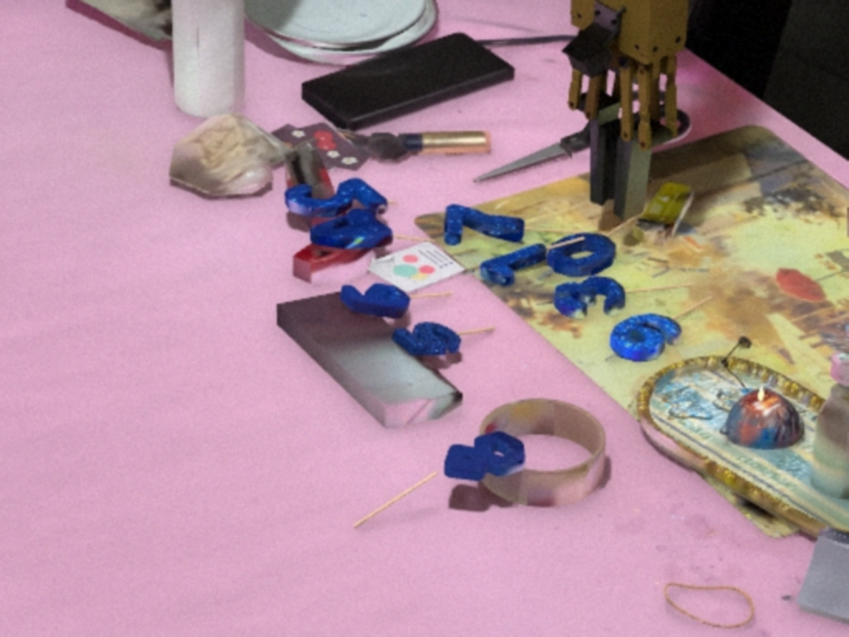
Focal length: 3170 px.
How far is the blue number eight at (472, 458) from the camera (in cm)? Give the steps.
Physical size ≈ 5.6 cm
Endpoints: (444, 464), (523, 449)
Apparent size = √((523 - 444)² + (464 - 449)²) = 80 px
Depth = focal length × physical size / apparent size = 3170 × 5.6 / 80 = 221.9 cm
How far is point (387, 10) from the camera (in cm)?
269.6
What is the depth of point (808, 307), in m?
2.355
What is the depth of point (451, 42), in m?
2.663
